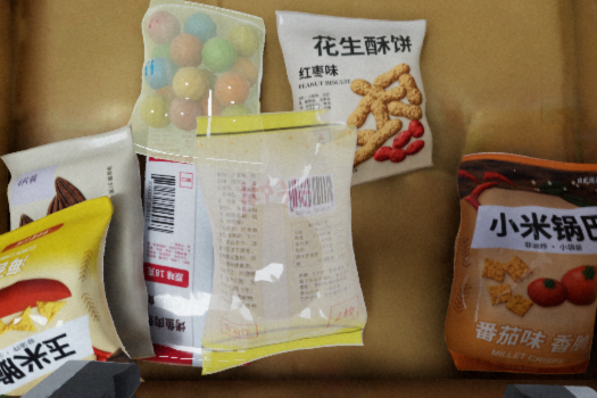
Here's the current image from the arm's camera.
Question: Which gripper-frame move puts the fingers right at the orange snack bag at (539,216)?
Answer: Right 10 centimeters, then up 3 centimeters, then forward 11 centimeters.

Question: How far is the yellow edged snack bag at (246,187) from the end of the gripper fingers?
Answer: Approximately 12 centimeters.

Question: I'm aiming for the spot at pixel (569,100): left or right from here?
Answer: Right.

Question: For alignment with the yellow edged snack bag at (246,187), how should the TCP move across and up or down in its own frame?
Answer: To line the gripper up with the yellow edged snack bag at (246,187) in its own frame, it should move 3 centimeters to the left and 4 centimeters up.

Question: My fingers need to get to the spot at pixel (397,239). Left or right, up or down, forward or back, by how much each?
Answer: Right 4 centimeters, then up 1 centimeter, then forward 14 centimeters.

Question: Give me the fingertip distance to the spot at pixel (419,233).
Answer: Approximately 15 centimeters.

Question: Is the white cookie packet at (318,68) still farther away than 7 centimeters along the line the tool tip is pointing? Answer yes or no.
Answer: Yes.

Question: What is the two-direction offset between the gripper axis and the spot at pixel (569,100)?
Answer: Aligning the claw with the spot at pixel (569,100) in the gripper frame takes 14 centimeters to the right and 9 centimeters up.

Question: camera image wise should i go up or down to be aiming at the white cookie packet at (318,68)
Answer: Up.

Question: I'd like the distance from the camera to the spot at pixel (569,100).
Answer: Approximately 22 centimeters.

